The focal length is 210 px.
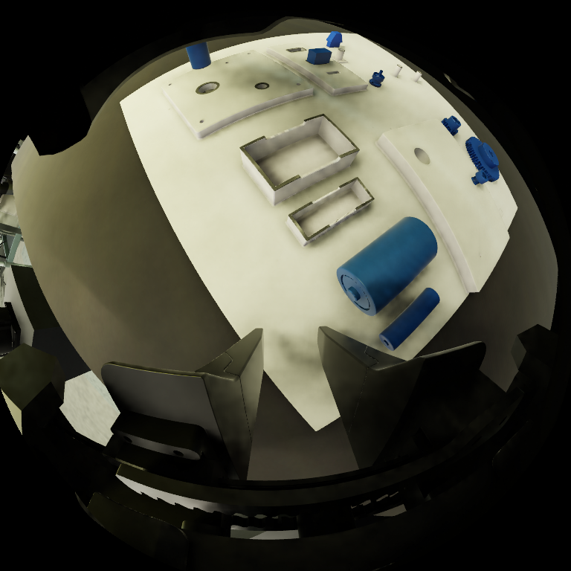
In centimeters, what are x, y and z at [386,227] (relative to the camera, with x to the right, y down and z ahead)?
(7.0, -4.0, 12.9)

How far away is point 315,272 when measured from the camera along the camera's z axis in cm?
12.4

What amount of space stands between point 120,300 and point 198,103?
169 millimetres

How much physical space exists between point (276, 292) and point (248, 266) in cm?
2.3

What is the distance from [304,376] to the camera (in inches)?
4.78

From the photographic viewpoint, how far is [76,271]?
117mm

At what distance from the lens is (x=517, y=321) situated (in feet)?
0.48

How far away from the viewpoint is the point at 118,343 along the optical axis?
0.390 feet

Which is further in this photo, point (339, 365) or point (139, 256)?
point (139, 256)

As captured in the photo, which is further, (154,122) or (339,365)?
(154,122)

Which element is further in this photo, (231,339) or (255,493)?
(231,339)

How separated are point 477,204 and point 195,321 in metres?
0.26

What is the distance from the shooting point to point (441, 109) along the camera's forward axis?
145mm

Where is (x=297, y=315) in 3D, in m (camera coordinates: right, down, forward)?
(0.007, 0.018, 0.123)

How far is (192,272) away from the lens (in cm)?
12.6

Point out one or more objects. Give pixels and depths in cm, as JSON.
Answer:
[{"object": "blue rectangular block", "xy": [313, 54], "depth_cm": 11.2}, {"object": "small blue cylinder", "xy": [414, 313], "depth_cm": 11.4}, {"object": "large blue cylinder", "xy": [392, 268], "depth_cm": 9.4}]

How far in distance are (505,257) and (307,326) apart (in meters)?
0.26

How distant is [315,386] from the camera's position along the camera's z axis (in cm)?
12.2
